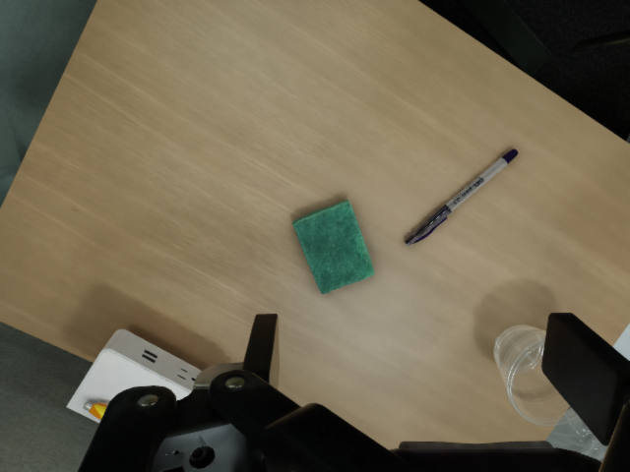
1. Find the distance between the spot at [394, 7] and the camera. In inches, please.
18.3 inches
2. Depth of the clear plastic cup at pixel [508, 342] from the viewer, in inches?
20.4 inches
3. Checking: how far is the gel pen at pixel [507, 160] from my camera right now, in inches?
19.6 inches
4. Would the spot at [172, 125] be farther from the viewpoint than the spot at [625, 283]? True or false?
False
